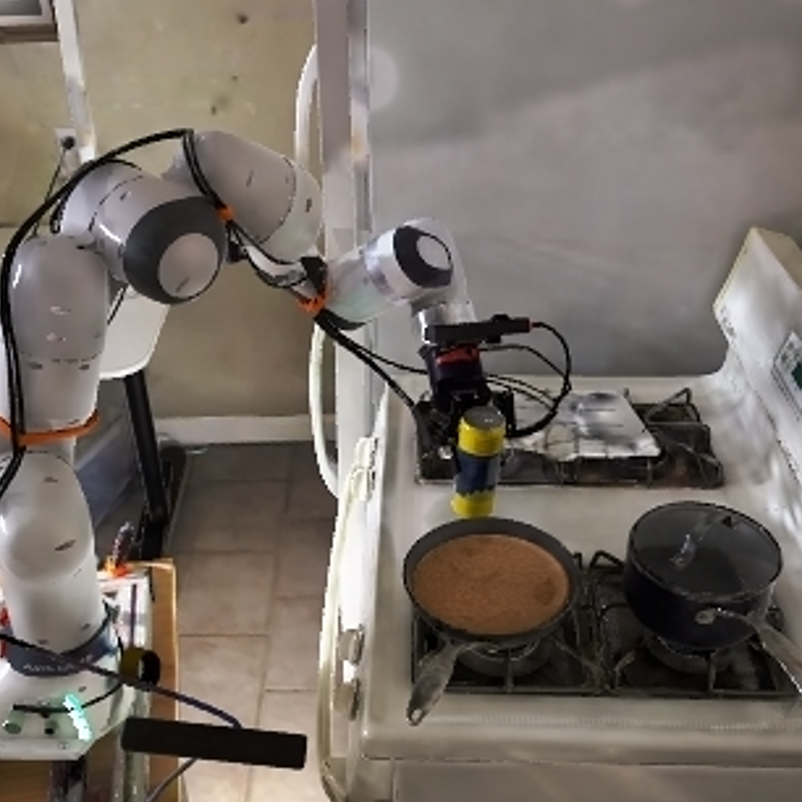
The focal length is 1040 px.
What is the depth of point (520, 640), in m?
1.144
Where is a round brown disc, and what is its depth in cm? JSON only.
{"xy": [475, 572], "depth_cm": 124.0}
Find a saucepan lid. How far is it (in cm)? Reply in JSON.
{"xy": [740, 554], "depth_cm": 115.8}
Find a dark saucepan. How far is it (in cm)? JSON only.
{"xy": [729, 630], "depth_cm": 114.1}
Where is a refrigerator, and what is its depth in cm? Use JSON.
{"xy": [349, 43], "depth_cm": 149.3}
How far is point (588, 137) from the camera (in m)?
1.545
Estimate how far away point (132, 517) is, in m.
2.933
